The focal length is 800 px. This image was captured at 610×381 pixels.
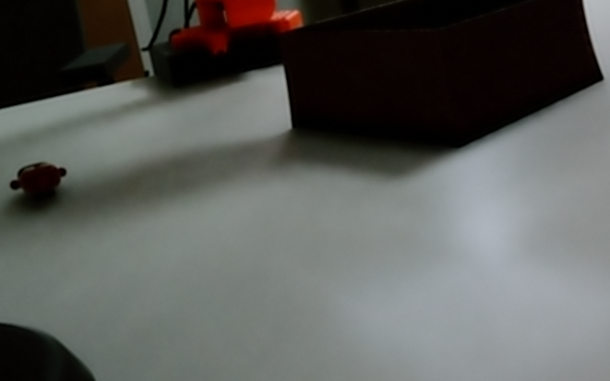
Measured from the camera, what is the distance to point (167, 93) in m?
0.614

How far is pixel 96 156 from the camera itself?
1.504ft

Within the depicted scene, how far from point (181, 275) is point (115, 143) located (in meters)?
0.227

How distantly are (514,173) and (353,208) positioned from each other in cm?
6.3

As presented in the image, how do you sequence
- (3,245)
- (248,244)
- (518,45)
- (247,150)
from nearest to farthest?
1. (248,244)
2. (3,245)
3. (518,45)
4. (247,150)

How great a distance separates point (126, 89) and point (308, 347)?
494mm

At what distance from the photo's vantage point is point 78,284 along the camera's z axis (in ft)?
0.926

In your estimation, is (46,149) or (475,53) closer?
(475,53)

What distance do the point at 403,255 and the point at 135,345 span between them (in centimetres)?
8.3

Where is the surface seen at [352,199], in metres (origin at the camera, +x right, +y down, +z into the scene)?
(0.018, 0.003, 0.309)

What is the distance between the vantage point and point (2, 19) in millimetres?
1566

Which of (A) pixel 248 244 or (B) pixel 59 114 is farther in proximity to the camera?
(B) pixel 59 114

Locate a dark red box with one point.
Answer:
(496, 38)

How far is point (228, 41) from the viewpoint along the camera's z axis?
25.22 inches

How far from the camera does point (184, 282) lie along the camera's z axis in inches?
10.46

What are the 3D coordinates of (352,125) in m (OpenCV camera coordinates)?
(0.023, -0.032, 0.397)

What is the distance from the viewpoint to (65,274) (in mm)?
294

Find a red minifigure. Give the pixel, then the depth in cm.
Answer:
[42,173], 37.9 cm

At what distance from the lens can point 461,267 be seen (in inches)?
9.27
